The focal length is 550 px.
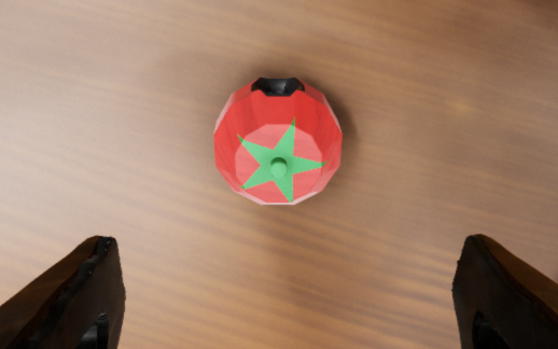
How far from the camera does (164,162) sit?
0.17m

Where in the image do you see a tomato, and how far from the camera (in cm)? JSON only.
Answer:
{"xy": [260, 164], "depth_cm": 13.9}

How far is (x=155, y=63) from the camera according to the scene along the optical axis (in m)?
0.16

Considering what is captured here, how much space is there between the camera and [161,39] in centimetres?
15.3

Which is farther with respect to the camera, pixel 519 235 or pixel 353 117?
pixel 519 235

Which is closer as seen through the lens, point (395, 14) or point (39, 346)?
point (39, 346)

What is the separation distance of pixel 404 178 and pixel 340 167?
0.068 feet

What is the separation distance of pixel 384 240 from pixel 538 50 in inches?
2.91

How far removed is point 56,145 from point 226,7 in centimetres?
6.7

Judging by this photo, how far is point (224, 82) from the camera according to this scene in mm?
159

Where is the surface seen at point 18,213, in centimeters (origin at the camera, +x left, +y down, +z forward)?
(8.5, 1.3, 17.7)

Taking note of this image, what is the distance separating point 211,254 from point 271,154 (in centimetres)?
6.2

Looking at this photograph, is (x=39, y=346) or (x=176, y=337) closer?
(x=39, y=346)

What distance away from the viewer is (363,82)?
159 millimetres

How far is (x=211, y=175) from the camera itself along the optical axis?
0.17m

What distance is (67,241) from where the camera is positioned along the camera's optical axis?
0.18 m

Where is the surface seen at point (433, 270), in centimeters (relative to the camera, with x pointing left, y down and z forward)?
(-5.4, 3.4, 19.1)

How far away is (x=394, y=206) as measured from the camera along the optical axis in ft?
0.59
